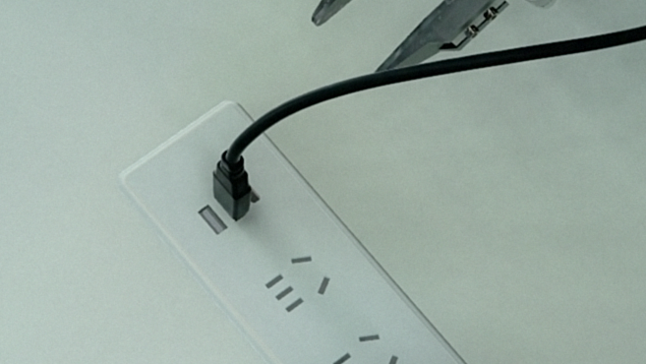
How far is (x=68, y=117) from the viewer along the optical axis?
4.468ft

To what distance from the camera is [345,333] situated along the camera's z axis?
1.32 metres

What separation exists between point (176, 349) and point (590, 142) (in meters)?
0.19

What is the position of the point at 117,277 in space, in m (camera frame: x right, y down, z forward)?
(-0.080, 0.038, 1.333)

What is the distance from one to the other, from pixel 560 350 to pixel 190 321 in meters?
0.14

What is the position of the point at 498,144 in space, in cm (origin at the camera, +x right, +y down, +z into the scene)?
(7.0, -1.5, 136.3)

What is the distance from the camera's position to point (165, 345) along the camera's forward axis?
1.32 meters

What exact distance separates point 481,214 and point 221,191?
0.345 feet

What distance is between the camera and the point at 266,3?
1.39 meters

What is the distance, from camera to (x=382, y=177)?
1.35 meters

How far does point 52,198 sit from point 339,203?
0.11 m

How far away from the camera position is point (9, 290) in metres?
1.33

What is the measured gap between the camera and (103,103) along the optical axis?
4.479 feet

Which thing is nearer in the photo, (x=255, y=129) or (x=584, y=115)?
(x=255, y=129)

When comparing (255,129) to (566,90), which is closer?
(255,129)

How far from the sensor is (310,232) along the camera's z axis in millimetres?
1340

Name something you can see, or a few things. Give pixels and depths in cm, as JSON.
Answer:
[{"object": "usb cable plug", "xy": [234, 193], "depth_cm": 131.6}, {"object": "black usb cable", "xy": [250, 132], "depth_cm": 128.5}]
